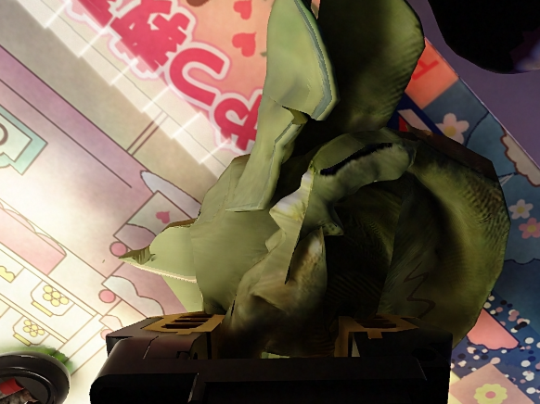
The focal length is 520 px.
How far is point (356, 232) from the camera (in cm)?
16.7
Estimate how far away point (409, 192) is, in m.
0.177
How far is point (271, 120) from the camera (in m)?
0.161
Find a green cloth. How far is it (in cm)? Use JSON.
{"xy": [291, 258], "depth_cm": 14.5}
